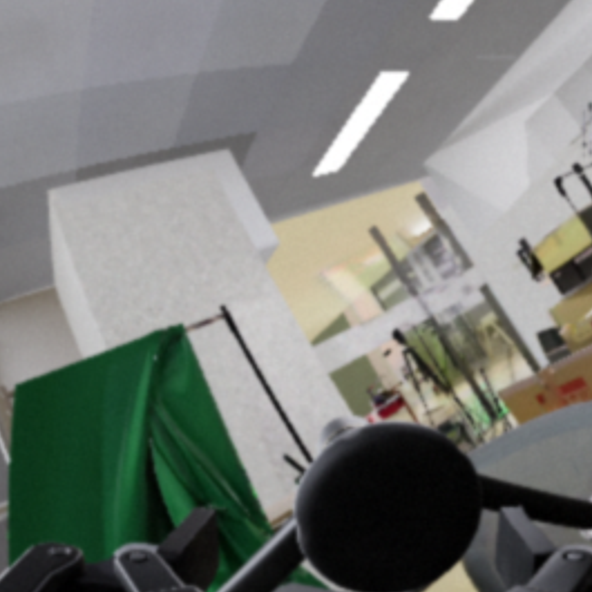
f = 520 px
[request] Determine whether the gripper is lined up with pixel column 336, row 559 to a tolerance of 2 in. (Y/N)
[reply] Y
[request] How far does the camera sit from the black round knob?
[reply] It's 6.6 in away.
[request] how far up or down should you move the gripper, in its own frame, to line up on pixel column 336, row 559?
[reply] In gripper coordinates, the vertical correction needed to align with pixel column 336, row 559 is 0.8 in down.
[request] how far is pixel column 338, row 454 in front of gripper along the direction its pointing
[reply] 0.6 in or so.
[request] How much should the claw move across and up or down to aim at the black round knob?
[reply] The move is 0.7 in to the right and 0.0 in up.
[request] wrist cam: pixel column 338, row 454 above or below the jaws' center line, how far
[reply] Just 0.8 in up.
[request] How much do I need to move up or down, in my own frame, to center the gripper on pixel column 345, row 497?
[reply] 0.2 in up relative to the gripper axis.
